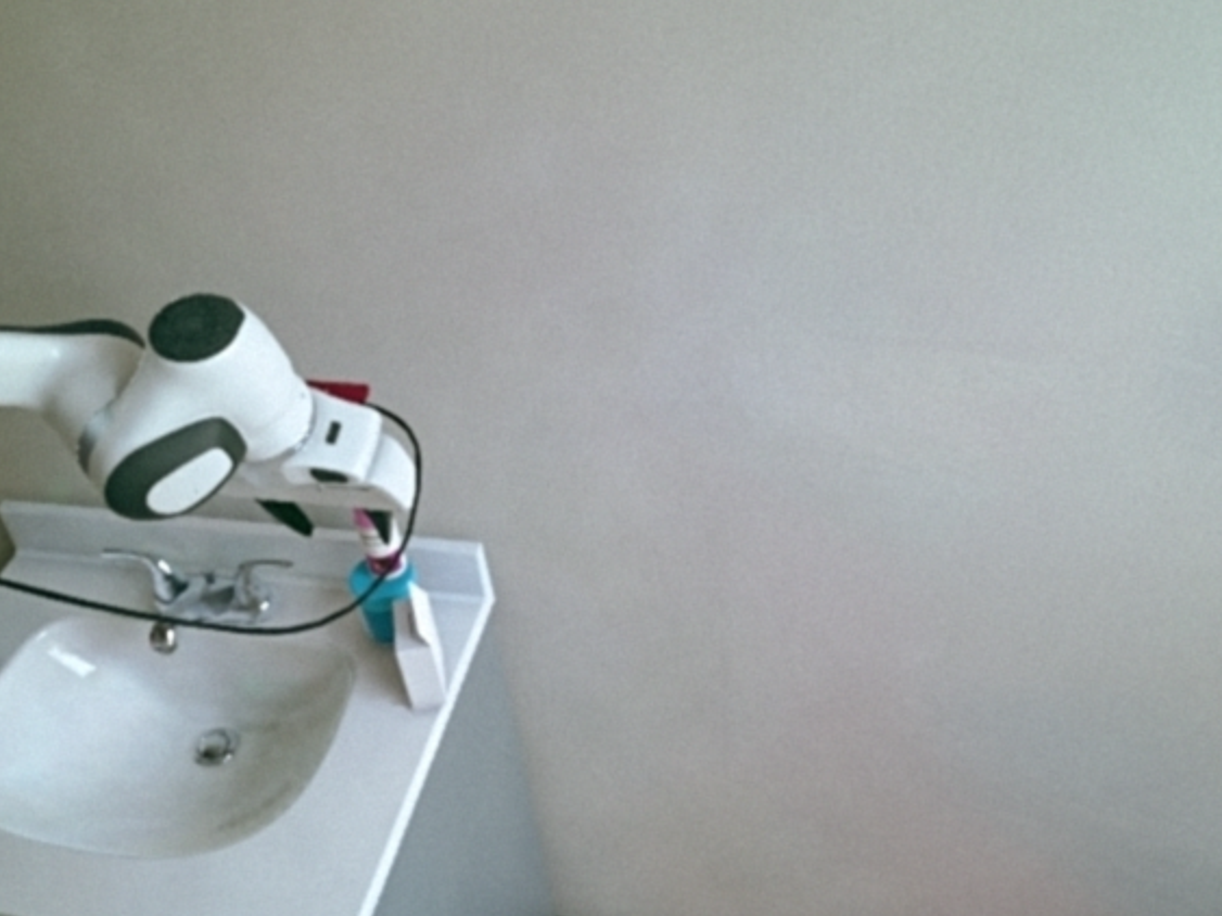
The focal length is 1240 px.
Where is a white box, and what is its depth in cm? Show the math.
Location: (428, 689)
Opposite edges: (404, 599), (433, 707)
Size in the image = sqrt((433 - 404)^2 + (707 - 599)^2) = 112 px
Real size ≈ 11.2 cm
Depth = focal length * real size / size in the image = 1240 * 11.2 / 112 = 124.0 cm
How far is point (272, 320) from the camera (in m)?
1.197
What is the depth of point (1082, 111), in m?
0.876
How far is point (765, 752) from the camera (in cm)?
146.3
